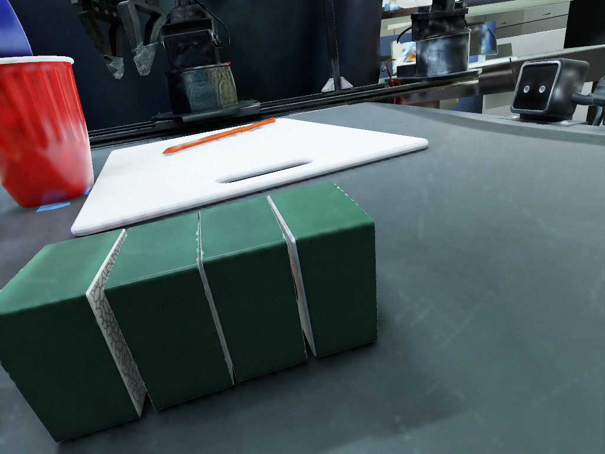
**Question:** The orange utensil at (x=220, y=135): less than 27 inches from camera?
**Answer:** Yes.

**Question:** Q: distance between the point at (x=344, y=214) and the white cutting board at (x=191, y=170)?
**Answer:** 10.2 inches.

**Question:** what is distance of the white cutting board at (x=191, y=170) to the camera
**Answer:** 12.5 inches.

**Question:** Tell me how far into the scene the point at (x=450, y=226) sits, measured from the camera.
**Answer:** 6.4 inches.

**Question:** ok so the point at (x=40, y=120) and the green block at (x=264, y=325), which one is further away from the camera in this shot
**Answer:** The point at (x=40, y=120).

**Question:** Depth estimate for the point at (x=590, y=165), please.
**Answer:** 8.3 inches.

